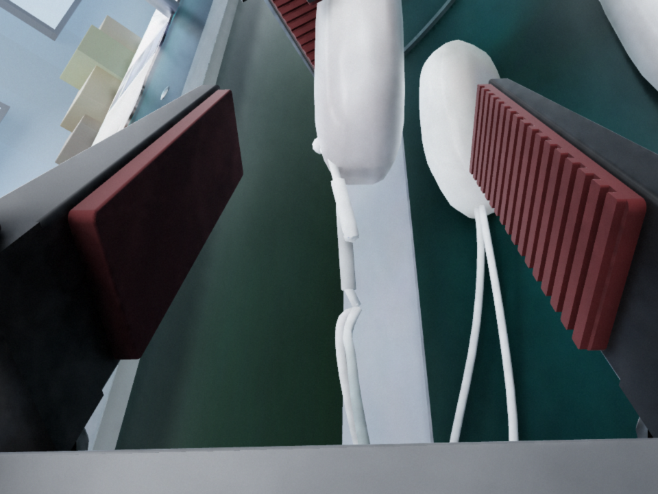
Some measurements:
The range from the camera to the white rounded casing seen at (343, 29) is 5.8 inches.
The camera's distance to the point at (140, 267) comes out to 2.6 inches.
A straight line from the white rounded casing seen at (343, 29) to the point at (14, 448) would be 5.3 inches long.
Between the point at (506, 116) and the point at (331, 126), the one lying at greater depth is the point at (331, 126).
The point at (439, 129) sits 7.6 inches from the camera.
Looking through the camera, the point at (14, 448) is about 2.0 inches away.
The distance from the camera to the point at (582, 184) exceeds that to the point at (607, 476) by 1.5 inches.
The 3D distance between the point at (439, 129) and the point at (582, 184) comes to 5.5 inches.
